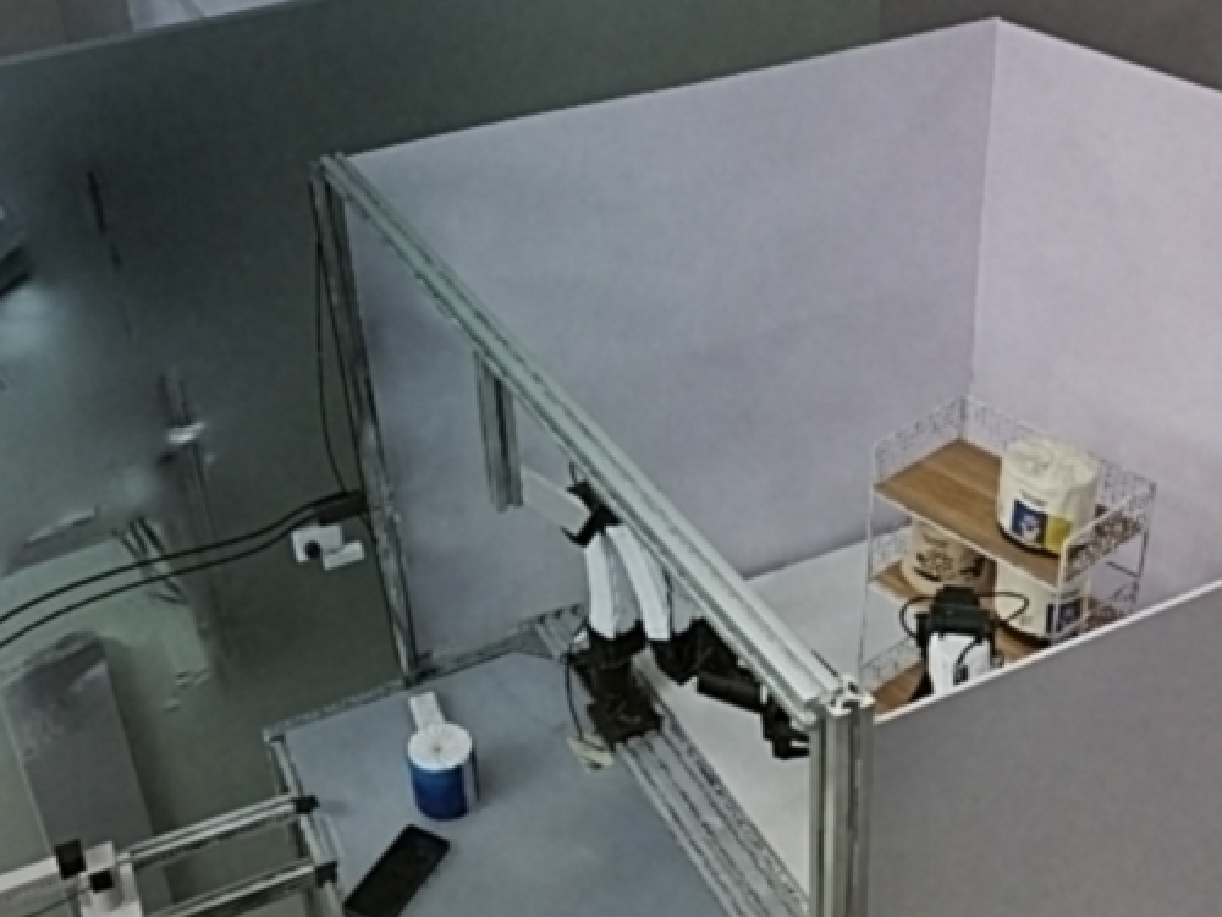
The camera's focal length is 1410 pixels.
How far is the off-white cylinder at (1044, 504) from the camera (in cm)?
184.8
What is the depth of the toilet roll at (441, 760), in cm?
201.0
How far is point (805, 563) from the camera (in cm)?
252.6
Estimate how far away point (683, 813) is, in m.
2.037
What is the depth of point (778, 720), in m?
1.934
